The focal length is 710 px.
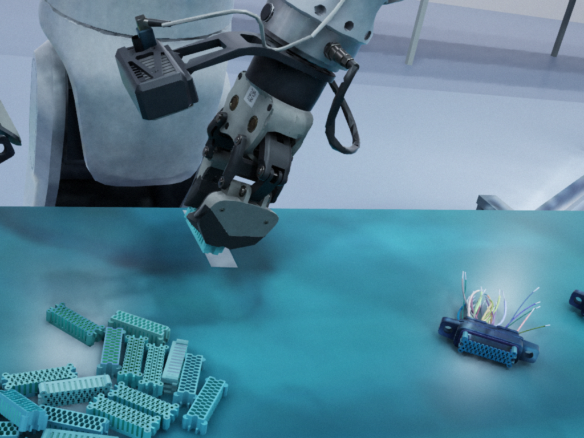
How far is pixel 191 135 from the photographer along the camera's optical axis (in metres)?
0.86

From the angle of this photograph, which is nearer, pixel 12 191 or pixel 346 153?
pixel 346 153

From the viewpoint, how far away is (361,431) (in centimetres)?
55.1

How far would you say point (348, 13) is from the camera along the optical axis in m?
0.48

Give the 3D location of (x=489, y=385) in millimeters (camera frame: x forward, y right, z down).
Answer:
(634, 176, 148)

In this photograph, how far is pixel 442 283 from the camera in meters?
0.79

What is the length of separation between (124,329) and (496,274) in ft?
1.47

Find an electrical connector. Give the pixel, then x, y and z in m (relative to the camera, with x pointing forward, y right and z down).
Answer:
(510,351), at (0.656, 0.201, 0.122)

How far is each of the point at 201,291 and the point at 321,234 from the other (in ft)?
0.67

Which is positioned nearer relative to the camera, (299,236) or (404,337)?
(404,337)

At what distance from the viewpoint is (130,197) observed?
1.21 metres

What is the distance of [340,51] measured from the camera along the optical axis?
0.48m

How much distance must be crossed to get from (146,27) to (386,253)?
445 millimetres

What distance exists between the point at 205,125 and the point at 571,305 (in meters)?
0.47

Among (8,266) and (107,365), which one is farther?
(8,266)

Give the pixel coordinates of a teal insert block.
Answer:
[73, 328]

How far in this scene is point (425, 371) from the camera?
0.64 m

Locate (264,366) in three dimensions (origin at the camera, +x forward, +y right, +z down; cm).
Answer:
(60.0, -2.3, 12.5)

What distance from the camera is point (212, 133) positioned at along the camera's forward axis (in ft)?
1.83
